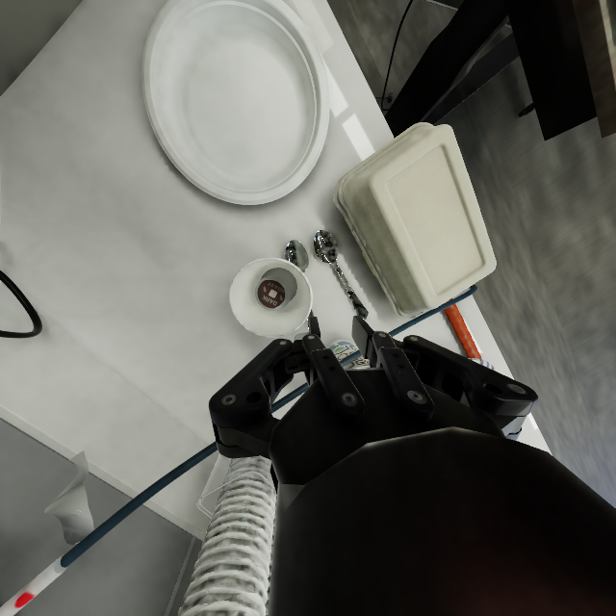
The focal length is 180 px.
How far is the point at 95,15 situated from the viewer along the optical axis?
0.216m

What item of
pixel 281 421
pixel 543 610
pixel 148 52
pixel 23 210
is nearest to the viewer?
pixel 543 610

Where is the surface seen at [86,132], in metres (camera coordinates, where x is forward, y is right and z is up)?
(0.242, -0.291, 0.230)

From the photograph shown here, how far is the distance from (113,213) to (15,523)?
365 millimetres

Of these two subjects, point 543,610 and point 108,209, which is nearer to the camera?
point 543,610

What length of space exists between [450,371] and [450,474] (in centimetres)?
8.6

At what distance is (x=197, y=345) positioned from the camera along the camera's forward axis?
1.071 feet

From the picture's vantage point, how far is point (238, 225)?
0.283 metres

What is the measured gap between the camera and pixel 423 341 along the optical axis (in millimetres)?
116

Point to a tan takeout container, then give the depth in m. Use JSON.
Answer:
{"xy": [401, 190], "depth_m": 0.219}

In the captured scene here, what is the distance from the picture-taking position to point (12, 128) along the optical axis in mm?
236

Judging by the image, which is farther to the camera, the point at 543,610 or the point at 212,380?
the point at 212,380

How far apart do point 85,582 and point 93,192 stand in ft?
1.522

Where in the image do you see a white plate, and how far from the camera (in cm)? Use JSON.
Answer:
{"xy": [255, 105], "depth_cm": 24.7}

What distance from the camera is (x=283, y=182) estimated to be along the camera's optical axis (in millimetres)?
256

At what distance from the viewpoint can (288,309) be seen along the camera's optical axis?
278 mm

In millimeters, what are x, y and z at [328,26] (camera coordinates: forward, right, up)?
(233, 26, 355)

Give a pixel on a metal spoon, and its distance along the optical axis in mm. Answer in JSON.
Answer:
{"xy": [327, 243], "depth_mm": 294}

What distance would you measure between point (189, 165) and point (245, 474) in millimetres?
454

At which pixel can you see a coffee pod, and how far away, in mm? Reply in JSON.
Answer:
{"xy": [273, 287], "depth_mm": 258}

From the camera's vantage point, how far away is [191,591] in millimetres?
193
